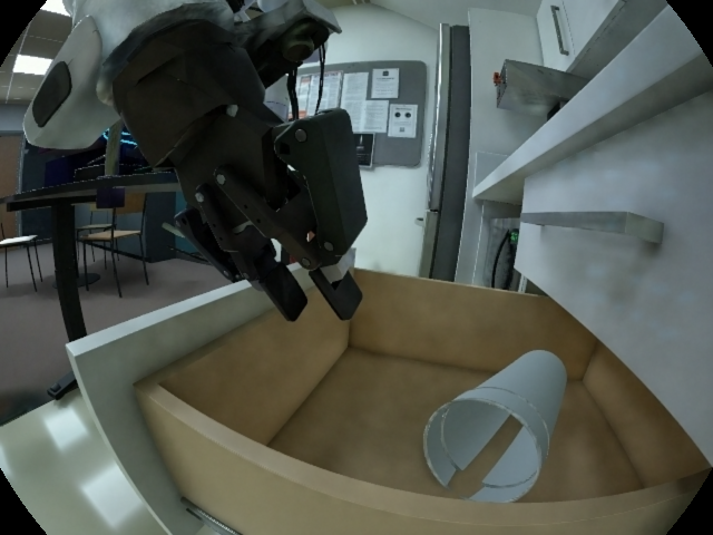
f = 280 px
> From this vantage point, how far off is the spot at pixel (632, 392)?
I'd say 8.9 in.
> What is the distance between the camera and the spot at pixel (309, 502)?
The depth is 3.4 in.
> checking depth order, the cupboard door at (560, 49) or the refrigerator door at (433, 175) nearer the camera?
The cupboard door is in front.
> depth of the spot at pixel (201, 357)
Looks like 6.4 in.
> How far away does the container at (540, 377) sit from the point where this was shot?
I'd estimate 9.5 in.
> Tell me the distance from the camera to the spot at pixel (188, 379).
The camera is 6.0 in from the spot at pixel (188, 379).
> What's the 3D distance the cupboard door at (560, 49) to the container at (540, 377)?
Around 40.9 in.
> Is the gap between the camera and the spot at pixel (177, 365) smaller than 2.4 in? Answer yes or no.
no
